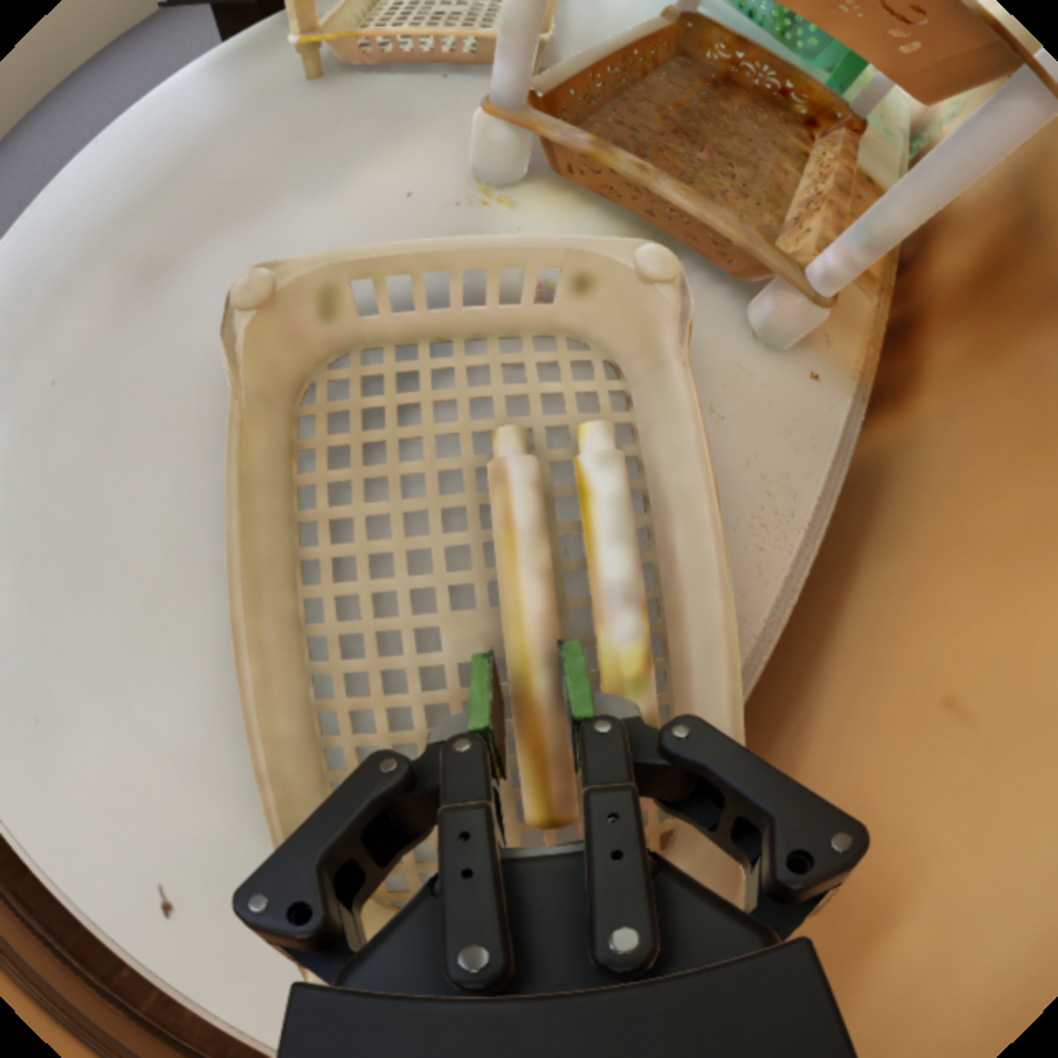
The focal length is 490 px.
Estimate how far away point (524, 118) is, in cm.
16.2
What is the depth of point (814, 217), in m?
0.205
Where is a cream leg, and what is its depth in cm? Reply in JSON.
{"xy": [534, 597], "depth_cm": 15.9}
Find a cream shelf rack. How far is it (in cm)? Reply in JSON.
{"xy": [344, 35], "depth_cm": 17.5}
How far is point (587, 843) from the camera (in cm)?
7.9
